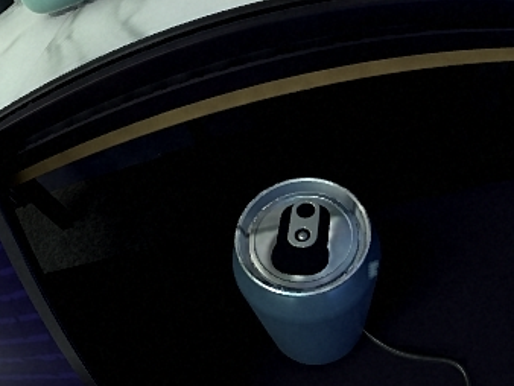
[INFO] grip width for the drink can located at <317, 318> (metres): 0.060
[INFO] depth of the drink can located at <317, 318> (metres): 0.131
